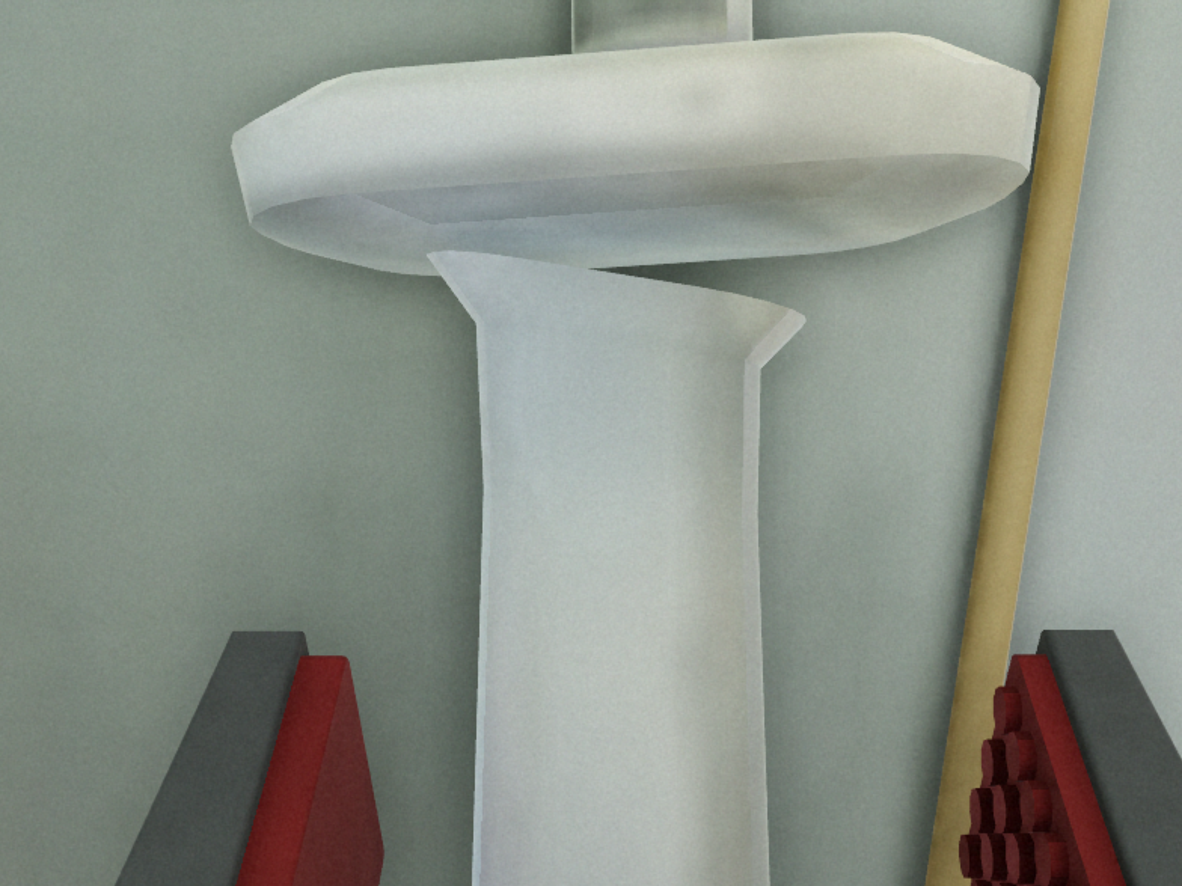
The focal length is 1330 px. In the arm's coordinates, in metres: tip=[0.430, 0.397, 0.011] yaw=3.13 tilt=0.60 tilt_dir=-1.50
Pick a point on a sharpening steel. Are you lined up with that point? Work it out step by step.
Sharpening steel: pixel (608, 488)
Where the gripper would land if lowered straight down: (677, 697)
Offset right in the image ≈ -0.004 m
Offset up in the image ≈ 0.020 m
Image right, in the arm's axes = (cos(yaw), sin(yaw)) = (cos(3.13), sin(3.13)) = (-1.000, 0.012)
Image up, in the arm's axes = (-sin(yaw), cos(yaw)) = (-0.012, -1.000)
Move = offset right × image right + offset up × image up = -0.004 × (-1.000, 0.012) + 0.020 × (-0.012, -1.000) = (0.004, -0.020) m
New position = tip + move = (0.430, 0.397) + (0.004, -0.020) = (0.434, 0.377) m
Length of the move = √(0.004² + (-0.020)²) = 0.02040 m
Lined up (within 0.02 m)? 0.02040 ≥ 0.02, so no
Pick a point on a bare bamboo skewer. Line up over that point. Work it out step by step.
Bare bamboo skewer: pixel (1035, 282)
Where the gripper would land if lowered straight down: (677, 697)
Offset right in the image ≈ 0.032 m
Offset up in the image ≈ 0.036 m
Image right, in the arm's axes = (cos(yaw), sin(yaw)) = (cos(3.13), sin(3.13)) = (-1.000, 0.012)
Image up, in the arm's axes = (-sin(yaw), cos(yaw)) = (-0.012, -1.000)
Move = offset right × image right + offset up × image up = 0.032 × (-1.000, 0.012) + 0.036 × (-0.012, -1.000) = (-0.032, -0.036) m
New position = tip + move = (0.430, 0.397) + (-0.032, -0.036) = (0.398, 0.361) m
Length of the move = √((-0.032)² + (-0.036)²) = 0.048 m
Lined up before the move (within 0.02 m)? 0.048 ≥ 0.02, so no
